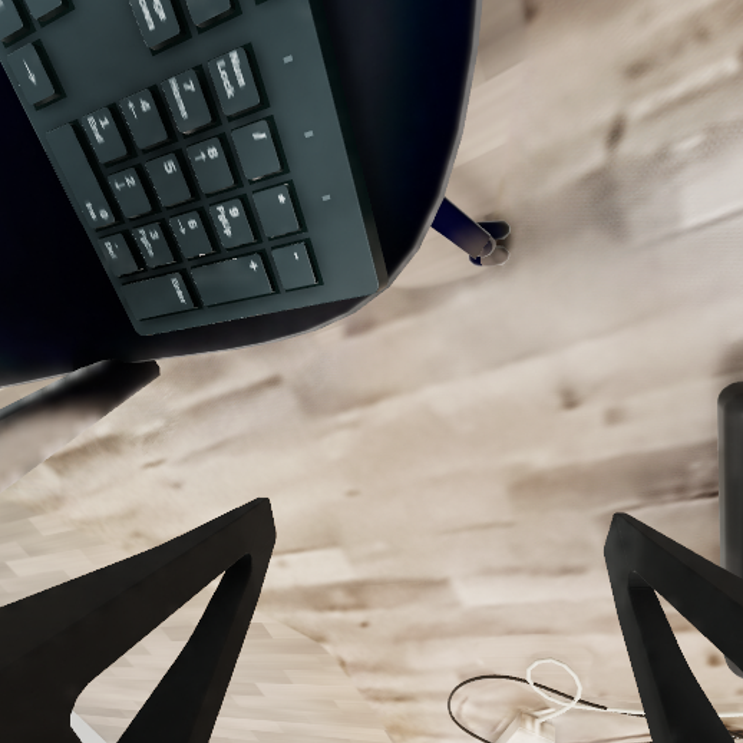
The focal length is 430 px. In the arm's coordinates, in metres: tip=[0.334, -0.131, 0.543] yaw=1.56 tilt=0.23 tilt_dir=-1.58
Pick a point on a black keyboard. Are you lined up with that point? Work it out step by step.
Black keyboard: pixel (205, 72)
Going straight down, the gripper lands at: (538, 259)
Error right in the picture ≈ -0.101 m
Error up in the picture ≈ 0.110 m
Picture right, in the arm's axes = (cos(yaw), sin(yaw)) = (cos(1.56), sin(1.56)) = (0.011, 1.000)
Picture up, in the arm's axes = (-sin(yaw), cos(yaw)) = (-1.000, 0.011)
Move = error right · picture right + error up · picture up = -0.101 · (0.011, 1.000) + 0.110 · (-1.000, 0.011) = (-0.111, -0.100) m
New position = tip + move = (0.334, -0.131) + (-0.111, -0.100) = (0.223, -0.231) m
Length of the move = √((-0.111)² + (-0.100)²) = 0.149 m
Lined up (within 0.02 m)? 0.149 ≥ 0.02, so no
